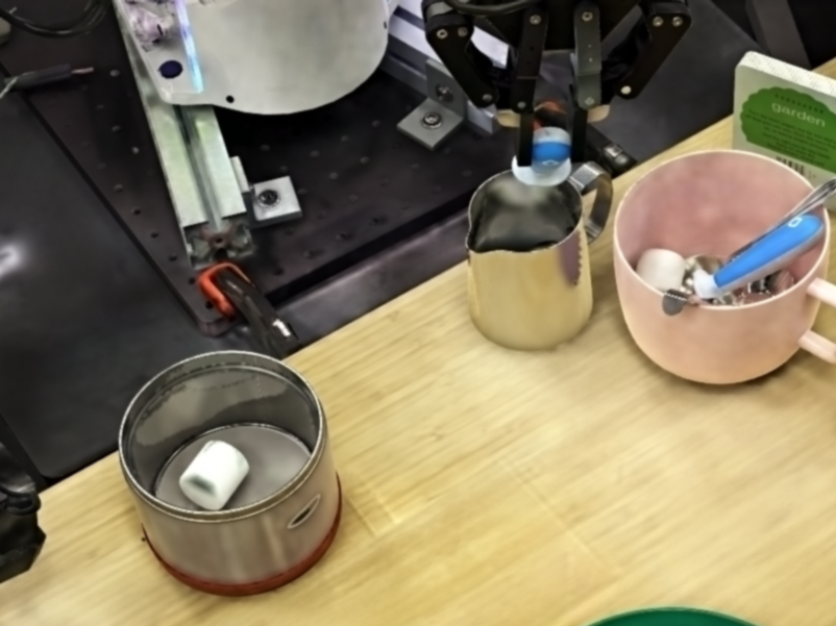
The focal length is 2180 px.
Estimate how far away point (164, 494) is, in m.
1.250
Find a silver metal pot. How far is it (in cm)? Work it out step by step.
Location: (216, 399)
Edge pixels: (194, 356), (273, 590)
Apparent size = √((273 − 194)² + (590 − 356)²) = 247 px
True size ≈ 14.0 cm
Depth = focal length × true size ÷ apparent size = 2180 × 14.0 ÷ 247 = 123.6 cm
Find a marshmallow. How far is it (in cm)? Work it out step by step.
Location: (216, 478)
Edge pixels: (194, 501), (234, 447)
Apparent size = √((234 − 194)² + (501 − 447)²) = 67 px
True size ≈ 3.9 cm
Depth = focal length × true size ÷ apparent size = 2180 × 3.9 ÷ 67 = 126.9 cm
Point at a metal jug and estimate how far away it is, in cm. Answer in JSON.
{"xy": [550, 286], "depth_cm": 129.4}
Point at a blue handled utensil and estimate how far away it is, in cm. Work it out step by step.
Location: (761, 258)
Edge pixels: (695, 292), (823, 224)
Apparent size = √((823 − 695)² + (292 − 224)²) = 145 px
True size ≈ 8.5 cm
Depth = focal length × true size ÷ apparent size = 2180 × 8.5 ÷ 145 = 127.8 cm
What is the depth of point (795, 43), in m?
2.497
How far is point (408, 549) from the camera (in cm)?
124.9
